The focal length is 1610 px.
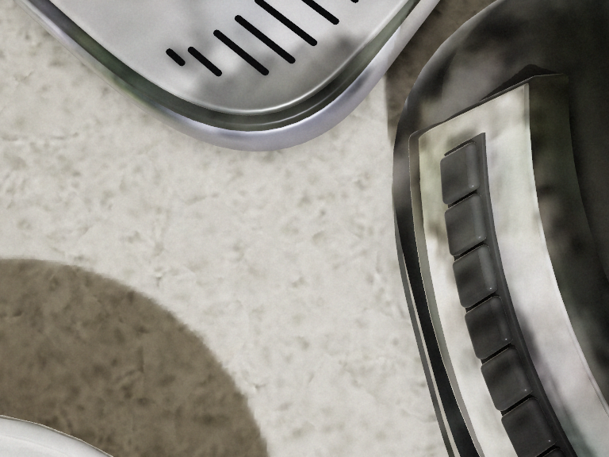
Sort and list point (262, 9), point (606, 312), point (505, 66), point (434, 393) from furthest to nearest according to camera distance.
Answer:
1. point (262, 9)
2. point (434, 393)
3. point (505, 66)
4. point (606, 312)

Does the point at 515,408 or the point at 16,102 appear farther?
the point at 16,102

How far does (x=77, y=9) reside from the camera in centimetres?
46.5

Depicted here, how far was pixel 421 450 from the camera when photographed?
1.447 feet

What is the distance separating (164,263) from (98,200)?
28 millimetres

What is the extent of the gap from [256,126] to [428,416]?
0.09m

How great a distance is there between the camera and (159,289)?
0.46 m

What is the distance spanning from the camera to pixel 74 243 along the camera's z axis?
469 millimetres

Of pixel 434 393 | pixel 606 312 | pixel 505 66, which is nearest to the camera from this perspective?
pixel 606 312

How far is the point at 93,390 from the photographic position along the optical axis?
458mm

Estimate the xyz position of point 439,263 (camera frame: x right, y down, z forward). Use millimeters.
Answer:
(32, 8, 379)

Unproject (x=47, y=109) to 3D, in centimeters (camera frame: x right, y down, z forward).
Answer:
(-7.6, -3.5, 48.0)

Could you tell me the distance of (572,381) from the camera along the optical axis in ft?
1.13

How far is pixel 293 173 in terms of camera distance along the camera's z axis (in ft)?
1.52

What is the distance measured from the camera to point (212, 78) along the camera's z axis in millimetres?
454

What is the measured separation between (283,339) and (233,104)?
6.7 cm

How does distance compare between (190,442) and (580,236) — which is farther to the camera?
(190,442)

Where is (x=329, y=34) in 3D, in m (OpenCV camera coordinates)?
(0.007, -0.054, 0.453)

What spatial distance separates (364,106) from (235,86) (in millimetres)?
39

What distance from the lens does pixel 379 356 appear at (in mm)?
449

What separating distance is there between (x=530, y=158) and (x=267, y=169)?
0.13 m

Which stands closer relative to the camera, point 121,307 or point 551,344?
point 551,344

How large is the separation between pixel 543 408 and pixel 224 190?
14.7 cm
